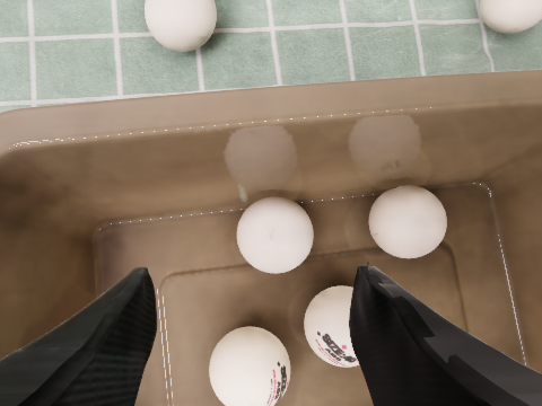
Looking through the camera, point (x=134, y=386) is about 4.0 inches away.
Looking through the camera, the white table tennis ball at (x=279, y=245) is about 7.9 inches away.
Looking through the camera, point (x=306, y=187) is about 9.0 inches away.
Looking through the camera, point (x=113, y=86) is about 9.6 inches away.
